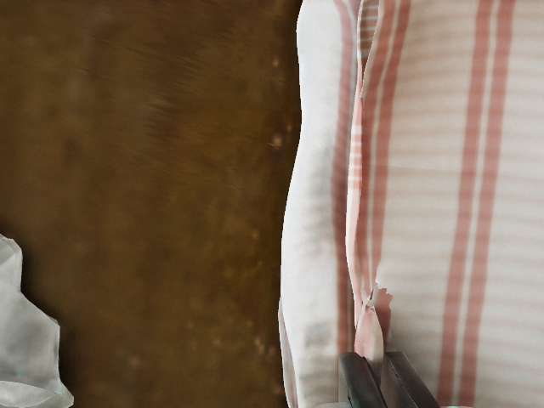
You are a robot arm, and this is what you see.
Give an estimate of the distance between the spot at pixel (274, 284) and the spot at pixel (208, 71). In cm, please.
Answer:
7.8 cm
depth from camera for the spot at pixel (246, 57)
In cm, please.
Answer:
18.5 cm
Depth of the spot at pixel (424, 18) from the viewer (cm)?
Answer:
15.8 cm
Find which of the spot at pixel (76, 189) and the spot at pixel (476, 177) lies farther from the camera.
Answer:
the spot at pixel (76, 189)
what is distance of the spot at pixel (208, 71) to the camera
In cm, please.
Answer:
18.5 cm
